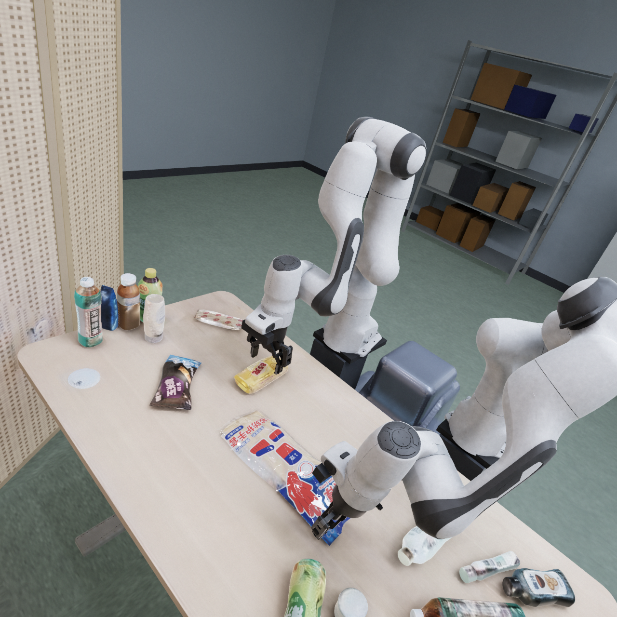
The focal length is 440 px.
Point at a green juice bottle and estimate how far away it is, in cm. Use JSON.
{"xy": [306, 577], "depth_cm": 78.4}
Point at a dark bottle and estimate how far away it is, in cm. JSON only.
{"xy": [532, 588], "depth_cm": 88.1}
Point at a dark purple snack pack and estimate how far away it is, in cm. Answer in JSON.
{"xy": [170, 396], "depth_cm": 112.0}
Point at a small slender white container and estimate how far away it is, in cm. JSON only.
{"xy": [476, 570], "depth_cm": 90.4}
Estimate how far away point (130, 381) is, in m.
1.165
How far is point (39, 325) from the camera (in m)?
1.451
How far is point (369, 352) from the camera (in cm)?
149.5
